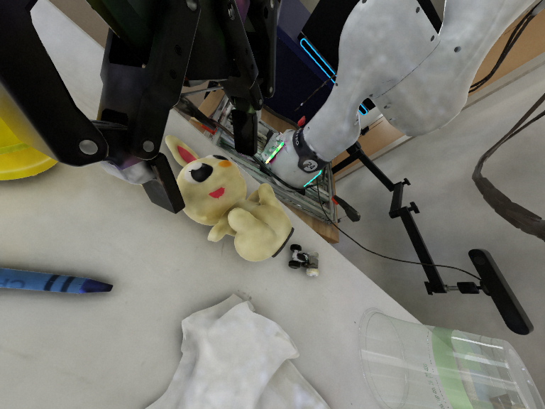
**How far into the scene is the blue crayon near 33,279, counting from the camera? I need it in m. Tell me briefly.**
0.083 m from the camera.

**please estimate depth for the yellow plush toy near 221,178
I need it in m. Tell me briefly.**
Around 0.118 m.

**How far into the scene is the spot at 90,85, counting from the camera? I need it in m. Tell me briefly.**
About 0.143 m.

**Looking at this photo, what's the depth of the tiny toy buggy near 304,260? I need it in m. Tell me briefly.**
0.184 m or so.

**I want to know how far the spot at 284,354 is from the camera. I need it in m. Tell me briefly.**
It's about 0.111 m away.

